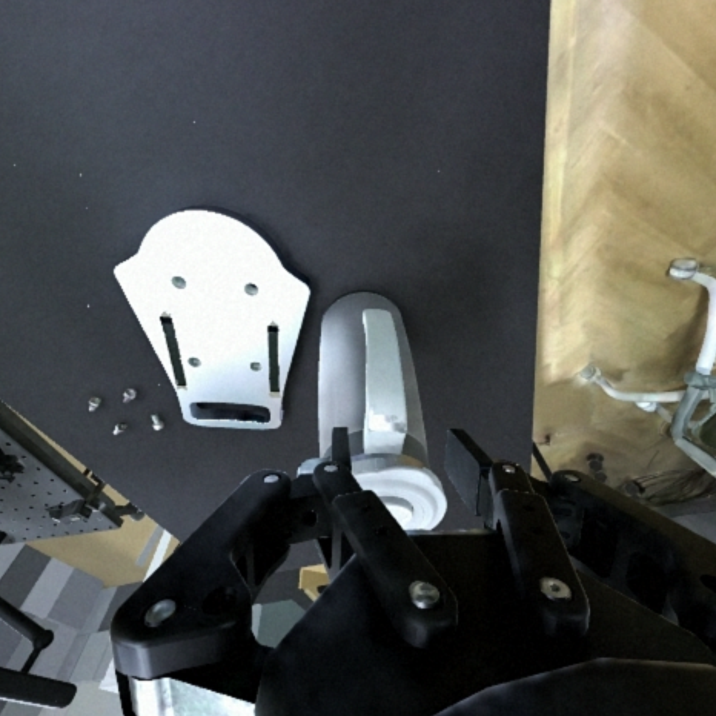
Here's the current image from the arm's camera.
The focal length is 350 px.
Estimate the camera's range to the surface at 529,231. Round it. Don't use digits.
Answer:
thirty-five centimetres
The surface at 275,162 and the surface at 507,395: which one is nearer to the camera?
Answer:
the surface at 275,162
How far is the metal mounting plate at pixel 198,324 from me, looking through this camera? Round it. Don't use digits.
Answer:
thirty-eight centimetres
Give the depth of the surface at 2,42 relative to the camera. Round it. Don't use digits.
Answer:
twenty-six centimetres
